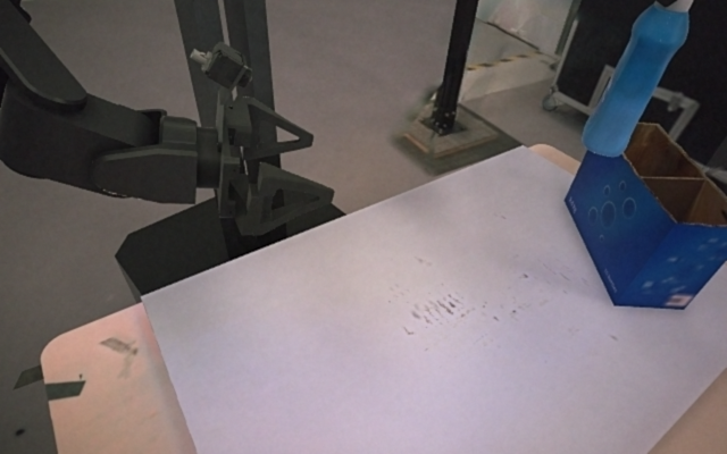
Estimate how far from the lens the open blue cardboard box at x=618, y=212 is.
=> roughly 62.3 cm
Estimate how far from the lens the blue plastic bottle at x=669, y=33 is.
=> roughly 45.3 cm
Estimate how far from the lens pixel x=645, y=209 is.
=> roughly 56.5 cm
